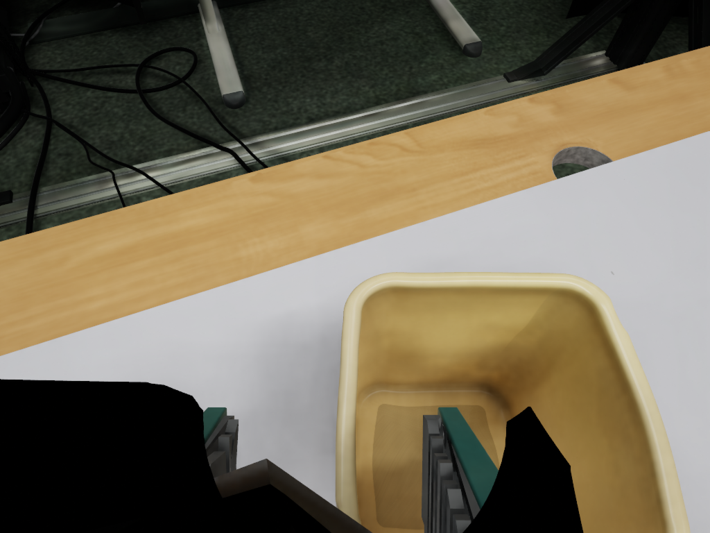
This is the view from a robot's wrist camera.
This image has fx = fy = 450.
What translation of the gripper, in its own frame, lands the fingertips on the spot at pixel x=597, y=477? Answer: 7.9 centimetres right, then 2.8 centimetres down, then 4.1 centimetres forward
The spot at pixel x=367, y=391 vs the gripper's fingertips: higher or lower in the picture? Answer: higher
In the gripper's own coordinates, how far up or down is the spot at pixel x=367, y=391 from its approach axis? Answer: 3.5 centimetres down
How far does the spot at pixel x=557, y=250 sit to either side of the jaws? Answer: 12.7 centimetres right
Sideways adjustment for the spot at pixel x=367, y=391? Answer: 1.1 centimetres right
